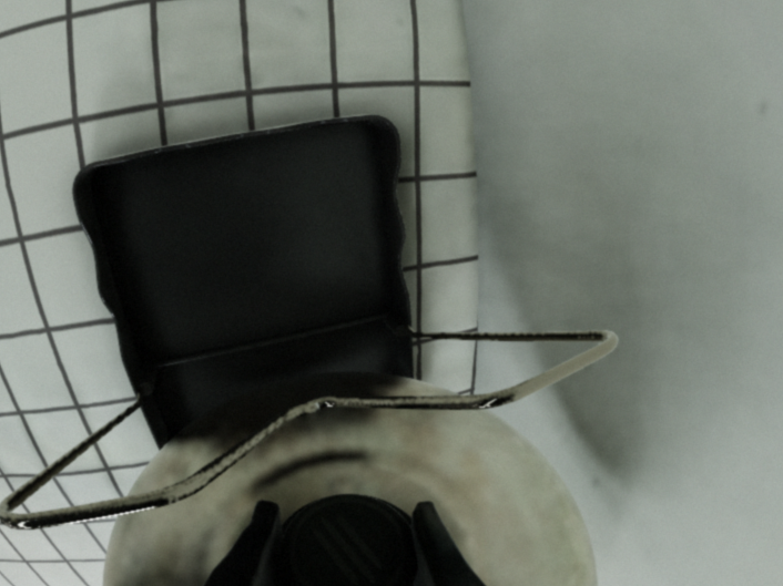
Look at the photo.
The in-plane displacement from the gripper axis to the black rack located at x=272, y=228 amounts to 1.4 in left and 2.5 in up.
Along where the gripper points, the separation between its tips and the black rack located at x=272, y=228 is 4.3 in.
